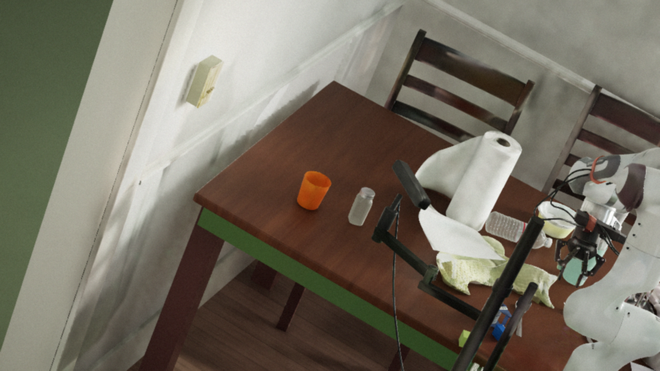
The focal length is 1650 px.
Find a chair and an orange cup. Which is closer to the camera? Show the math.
Chair: pixel (649, 126), depth ≈ 541.4 cm
Orange cup: pixel (316, 192), depth ≈ 448.7 cm
Compare the depths: 448.7 < 541.4
Closer: orange cup
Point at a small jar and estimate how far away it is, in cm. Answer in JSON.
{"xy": [354, 216], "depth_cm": 452.8}
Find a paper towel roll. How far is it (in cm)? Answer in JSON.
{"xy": [478, 161], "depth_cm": 464.0}
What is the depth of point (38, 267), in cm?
420.7
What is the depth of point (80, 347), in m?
4.40
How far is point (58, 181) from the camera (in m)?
4.08
